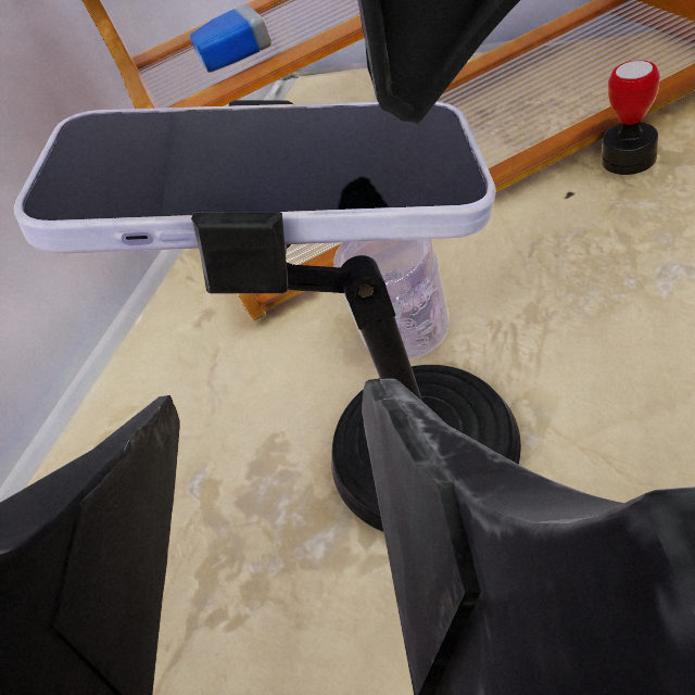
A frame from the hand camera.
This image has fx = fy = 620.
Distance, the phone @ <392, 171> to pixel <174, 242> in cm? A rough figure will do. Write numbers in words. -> seven centimetres
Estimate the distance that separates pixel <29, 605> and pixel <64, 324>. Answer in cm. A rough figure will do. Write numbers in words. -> fifty centimetres
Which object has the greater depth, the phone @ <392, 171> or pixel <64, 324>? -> pixel <64, 324>
